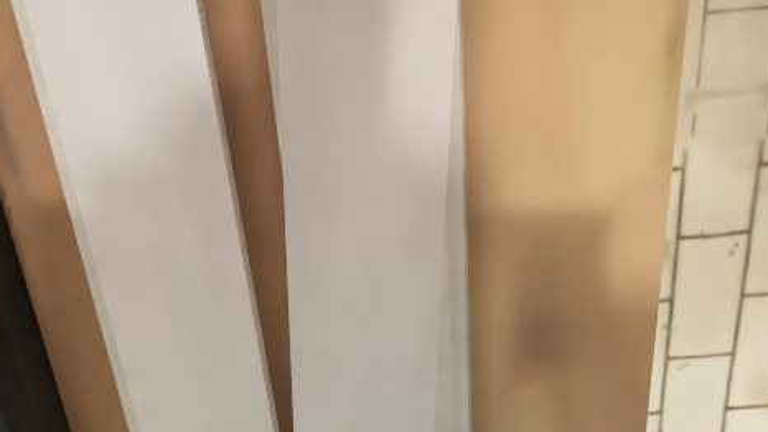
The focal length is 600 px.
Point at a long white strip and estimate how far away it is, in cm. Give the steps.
Location: (346, 175)
Opposite edges: (285, 216), (444, 216)
Size in pixels = 444 − 285 = 159 px
Actual size ≈ 2.7 cm
Distance from the camera = focal length × actual size ÷ size in pixels = 600 × 2.7 ÷ 159 = 10.2 cm
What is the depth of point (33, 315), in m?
0.12
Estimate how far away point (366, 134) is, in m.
0.10
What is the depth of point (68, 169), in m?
0.10
